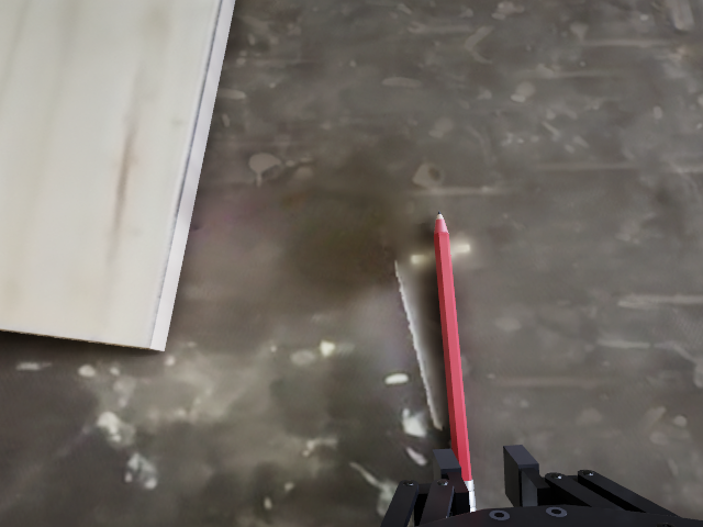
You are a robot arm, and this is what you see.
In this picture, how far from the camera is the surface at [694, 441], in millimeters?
The surface at [694, 441] sits about 225 mm away.
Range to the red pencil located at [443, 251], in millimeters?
237 mm or so.
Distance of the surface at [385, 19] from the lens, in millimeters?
Roughly 271 mm.
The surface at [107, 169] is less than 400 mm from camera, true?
Yes
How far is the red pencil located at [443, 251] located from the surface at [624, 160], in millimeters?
Roughly 100 mm.
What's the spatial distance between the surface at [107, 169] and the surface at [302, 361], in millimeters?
roughly 119 mm
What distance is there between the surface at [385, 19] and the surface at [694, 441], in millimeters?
239 mm or so.
